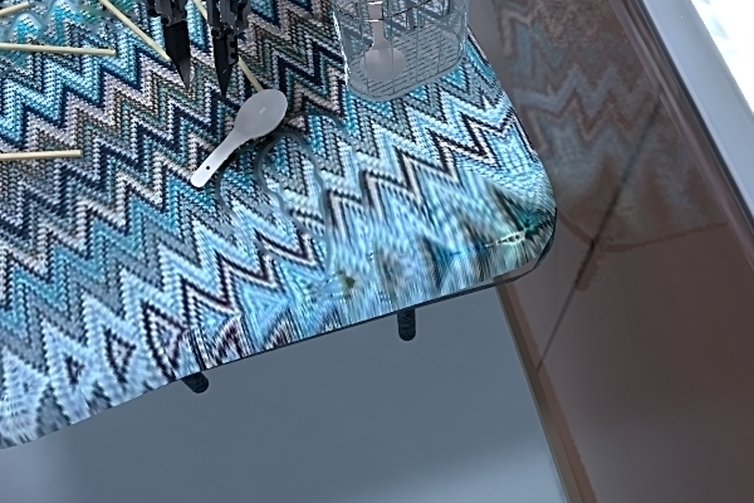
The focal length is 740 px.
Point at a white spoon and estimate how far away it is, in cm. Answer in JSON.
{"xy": [264, 120], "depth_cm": 78.1}
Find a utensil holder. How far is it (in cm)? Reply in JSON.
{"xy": [448, 18], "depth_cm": 74.1}
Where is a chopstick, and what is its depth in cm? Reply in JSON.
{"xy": [78, 52], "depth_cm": 80.6}
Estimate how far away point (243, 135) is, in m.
0.76
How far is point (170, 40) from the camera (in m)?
0.64
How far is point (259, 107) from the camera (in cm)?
78.4
